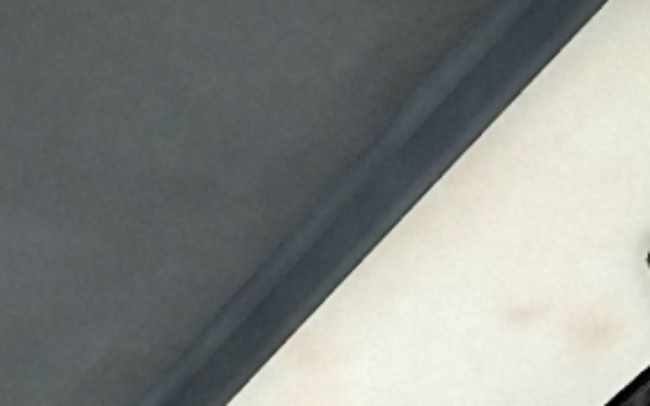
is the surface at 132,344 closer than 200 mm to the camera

no

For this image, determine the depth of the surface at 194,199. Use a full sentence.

The surface at 194,199 appears at a camera distance of 429 mm.

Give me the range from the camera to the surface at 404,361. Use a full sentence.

The estimated depth of the surface at 404,361 from the camera is 486 mm.

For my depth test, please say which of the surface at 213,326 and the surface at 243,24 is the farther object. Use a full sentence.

Of the surface at 213,326 and the surface at 243,24, the more remote from the camera is the surface at 213,326.

